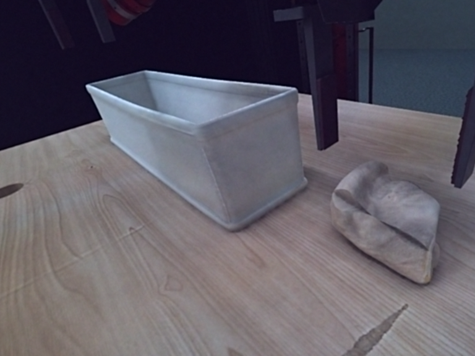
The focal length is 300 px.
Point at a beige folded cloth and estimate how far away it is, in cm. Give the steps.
Location: (386, 226)
Edge pixels: (369, 255), (415, 184)
Size in the image = √((415 - 369)² + (255 - 184)²) = 85 px
Physical size ≈ 6.2 cm
Depth = focal length × physical size / size in the image = 300 × 6.2 / 85 = 21.9 cm
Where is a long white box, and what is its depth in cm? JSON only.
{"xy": [179, 121], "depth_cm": 23.2}
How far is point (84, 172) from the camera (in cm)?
43.2
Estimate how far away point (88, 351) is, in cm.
18.5
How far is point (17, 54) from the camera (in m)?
1.281
